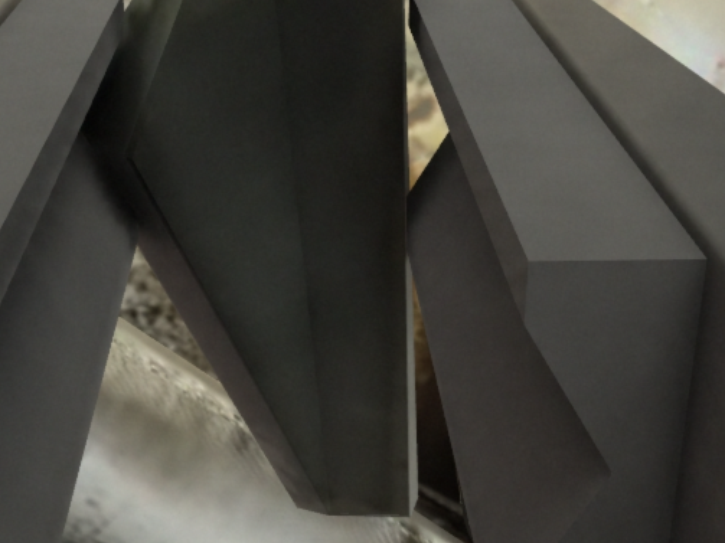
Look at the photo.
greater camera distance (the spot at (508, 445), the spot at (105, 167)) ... The spot at (105, 167).
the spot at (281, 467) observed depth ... 0.128 meters.
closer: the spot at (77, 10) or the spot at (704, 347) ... The spot at (704, 347).
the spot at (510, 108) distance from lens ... 0.075 meters.
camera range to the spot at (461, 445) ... 0.076 meters.
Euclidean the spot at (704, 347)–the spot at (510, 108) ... 0.024 meters.
